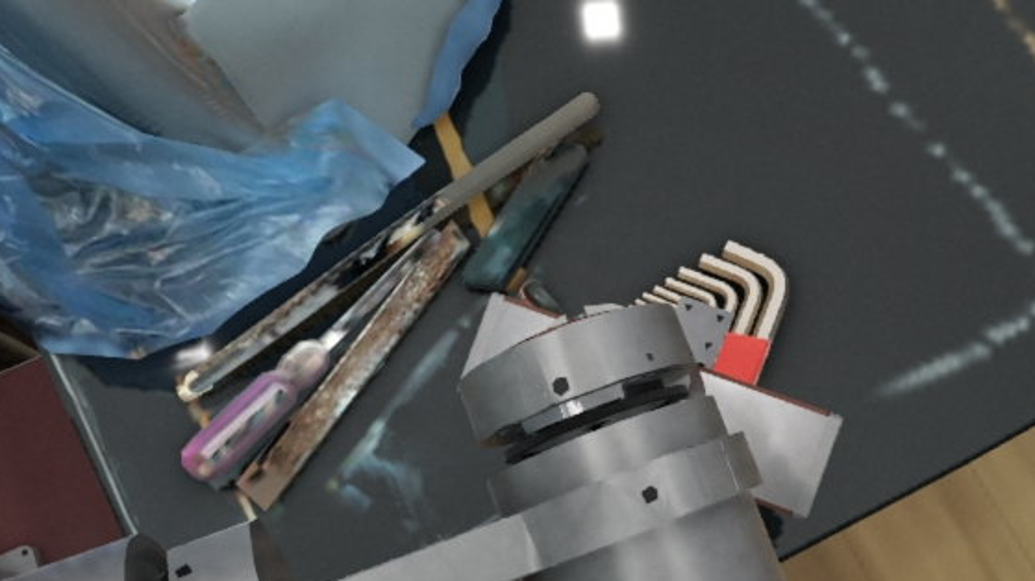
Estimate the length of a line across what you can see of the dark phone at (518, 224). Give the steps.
Physical size ≈ 11.1 cm
Edge pixels: (478, 288), (571, 142)
Size in the image = √((571 − 478)² + (288 − 142)²) = 173 px
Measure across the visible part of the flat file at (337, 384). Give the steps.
Physical size ≈ 20.0 cm
Edge pixels: (251, 498), (458, 227)
Size in the image = √((458 − 251)² + (498 − 227)²) = 341 px
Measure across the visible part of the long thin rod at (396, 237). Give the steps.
Physical size ≈ 30.2 cm
Edge pixels: (179, 393), (594, 97)
Size in the image = √((594 − 179)² + (393 − 97)²) = 510 px
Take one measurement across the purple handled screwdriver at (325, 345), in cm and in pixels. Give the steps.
Physical size ≈ 19.5 cm
Edge pixels: (189, 473), (440, 238)
Size in the image = √((440 − 189)² + (473 − 238)²) = 344 px
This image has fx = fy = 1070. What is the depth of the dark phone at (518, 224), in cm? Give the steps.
Distance from the camera = focal length × physical size / size in the image = 1070 × 11.1 / 173 = 68.7 cm
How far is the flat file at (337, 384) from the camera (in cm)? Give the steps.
Distance from the camera = focal length × physical size / size in the image = 1070 × 20.0 / 341 = 62.8 cm
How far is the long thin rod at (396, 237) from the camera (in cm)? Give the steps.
Distance from the camera = focal length × physical size / size in the image = 1070 × 30.2 / 510 = 63.4 cm
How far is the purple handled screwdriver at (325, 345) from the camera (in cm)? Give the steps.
Distance from the camera = focal length × physical size / size in the image = 1070 × 19.5 / 344 = 60.7 cm
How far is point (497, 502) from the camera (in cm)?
27.7
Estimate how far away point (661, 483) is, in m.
0.256
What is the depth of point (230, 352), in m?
0.627
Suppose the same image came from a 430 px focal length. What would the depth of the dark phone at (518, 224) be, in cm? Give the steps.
Distance from the camera = focal length × physical size / size in the image = 430 × 11.1 / 173 = 27.6 cm
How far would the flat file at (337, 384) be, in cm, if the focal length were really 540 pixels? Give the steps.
Distance from the camera = focal length × physical size / size in the image = 540 × 20.0 / 341 = 31.7 cm
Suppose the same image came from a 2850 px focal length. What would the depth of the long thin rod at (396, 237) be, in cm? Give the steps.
Distance from the camera = focal length × physical size / size in the image = 2850 × 30.2 / 510 = 168.8 cm
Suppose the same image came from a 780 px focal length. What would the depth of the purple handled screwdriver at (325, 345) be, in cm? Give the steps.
Distance from the camera = focal length × physical size / size in the image = 780 × 19.5 / 344 = 44.2 cm
